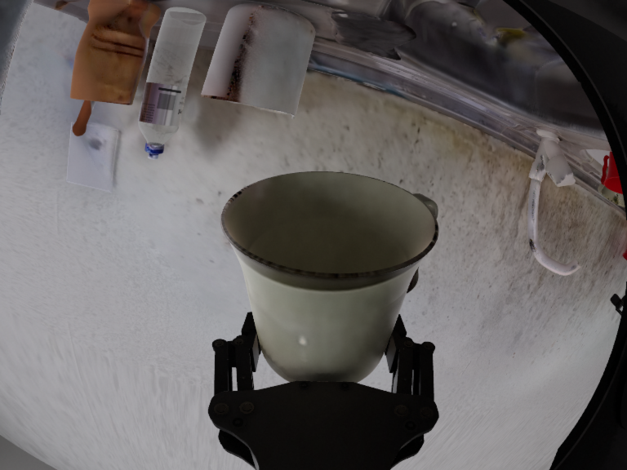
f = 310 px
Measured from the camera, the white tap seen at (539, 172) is 17.0 in away.
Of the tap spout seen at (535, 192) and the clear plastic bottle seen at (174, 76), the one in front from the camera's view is the clear plastic bottle.
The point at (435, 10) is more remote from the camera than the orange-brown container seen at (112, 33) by 1.9 in.
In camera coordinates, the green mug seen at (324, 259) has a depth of 7.1 in.
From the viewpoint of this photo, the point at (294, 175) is 6.3 in away.
